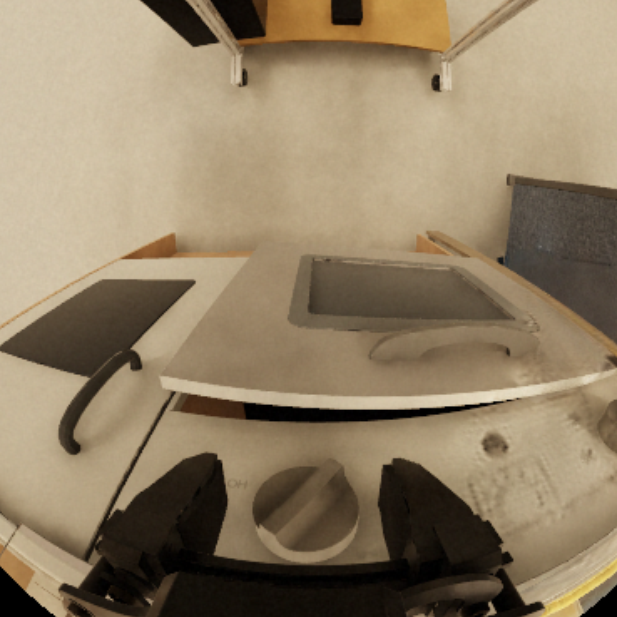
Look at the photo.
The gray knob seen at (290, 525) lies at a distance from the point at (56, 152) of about 103.2cm.
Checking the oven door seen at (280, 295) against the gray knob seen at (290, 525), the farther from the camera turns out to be the oven door.
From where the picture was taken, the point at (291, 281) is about 27.8cm away.
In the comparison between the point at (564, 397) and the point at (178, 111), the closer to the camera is the point at (564, 397).
